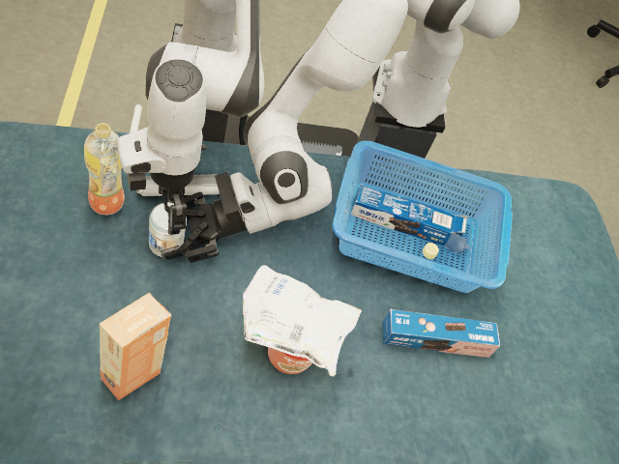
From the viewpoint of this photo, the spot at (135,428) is one hundred sixteen centimetres away.
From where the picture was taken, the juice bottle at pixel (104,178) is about one hundred twenty-nine centimetres away.
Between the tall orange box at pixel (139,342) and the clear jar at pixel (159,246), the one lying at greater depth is the clear jar.
